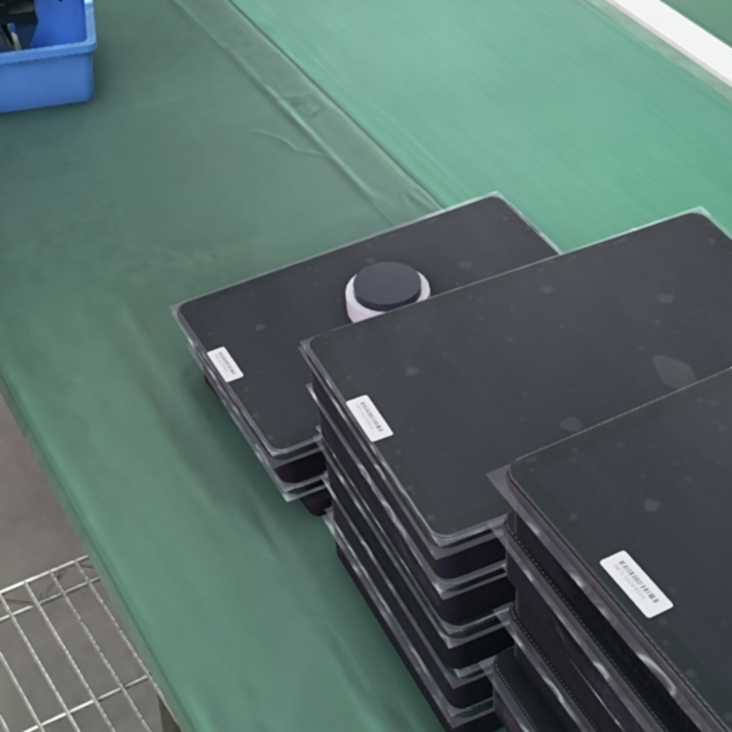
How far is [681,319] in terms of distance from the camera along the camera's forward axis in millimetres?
772

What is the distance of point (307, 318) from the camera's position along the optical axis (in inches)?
37.39

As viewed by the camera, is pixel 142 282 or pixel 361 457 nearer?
pixel 361 457

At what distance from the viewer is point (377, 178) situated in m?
1.157

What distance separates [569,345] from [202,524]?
0.857ft

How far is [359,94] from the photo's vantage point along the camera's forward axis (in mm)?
1262

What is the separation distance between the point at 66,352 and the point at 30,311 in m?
0.056

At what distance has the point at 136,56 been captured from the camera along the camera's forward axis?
51.84 inches

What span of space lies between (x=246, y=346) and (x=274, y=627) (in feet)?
0.605

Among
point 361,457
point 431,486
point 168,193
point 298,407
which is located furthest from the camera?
point 168,193

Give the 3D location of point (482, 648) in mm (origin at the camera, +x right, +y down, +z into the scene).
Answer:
(56, 135, 729)

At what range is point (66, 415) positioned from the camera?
3.203 feet

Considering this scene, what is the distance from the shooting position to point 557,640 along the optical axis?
2.028 ft

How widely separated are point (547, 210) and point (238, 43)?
13.91 inches

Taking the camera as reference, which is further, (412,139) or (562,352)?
(412,139)

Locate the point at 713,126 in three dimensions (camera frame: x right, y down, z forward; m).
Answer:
(0.279, -0.192, 1.223)

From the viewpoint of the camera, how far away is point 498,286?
0.800m

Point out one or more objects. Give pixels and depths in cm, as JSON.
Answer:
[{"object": "wire shelf", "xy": [168, 721], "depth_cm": 122.7}, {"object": "black rectangular slab", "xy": [474, 631], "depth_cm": 71.5}]
